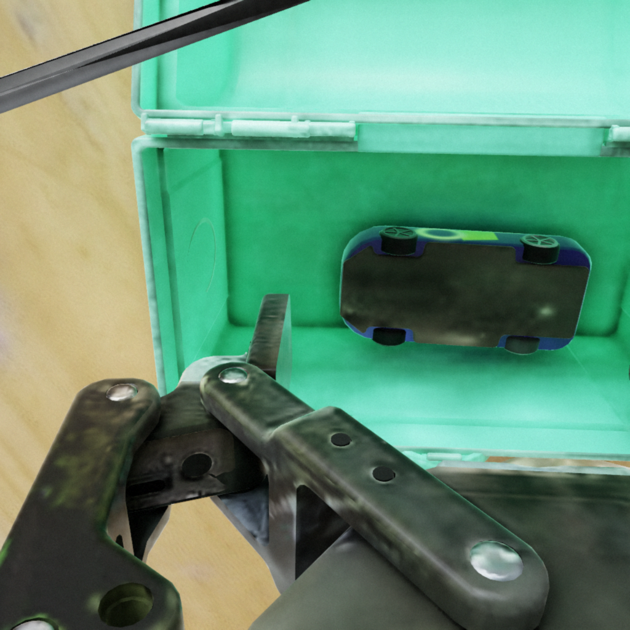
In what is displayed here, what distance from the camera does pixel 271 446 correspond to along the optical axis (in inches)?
3.82

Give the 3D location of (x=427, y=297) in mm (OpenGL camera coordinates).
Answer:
(31, 5, -182)

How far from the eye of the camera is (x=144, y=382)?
113 millimetres

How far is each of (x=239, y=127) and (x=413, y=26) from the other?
6.6cm

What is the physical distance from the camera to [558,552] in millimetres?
82

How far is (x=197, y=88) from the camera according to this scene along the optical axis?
0.15 metres

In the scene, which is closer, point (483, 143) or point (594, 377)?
point (483, 143)

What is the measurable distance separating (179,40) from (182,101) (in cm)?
11.6

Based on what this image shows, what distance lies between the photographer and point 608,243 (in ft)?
0.64

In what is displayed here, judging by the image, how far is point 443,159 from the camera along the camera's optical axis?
0.19 meters

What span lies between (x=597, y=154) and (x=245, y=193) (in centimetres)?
10.1

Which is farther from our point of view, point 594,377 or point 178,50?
point 594,377

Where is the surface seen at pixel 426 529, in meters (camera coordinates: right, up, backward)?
(0.013, -0.025, -0.077)

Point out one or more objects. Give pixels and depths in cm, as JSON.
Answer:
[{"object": "toy car", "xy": [385, 296], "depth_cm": 18.2}]

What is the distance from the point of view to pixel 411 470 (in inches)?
3.40

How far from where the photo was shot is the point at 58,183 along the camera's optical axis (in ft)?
0.65
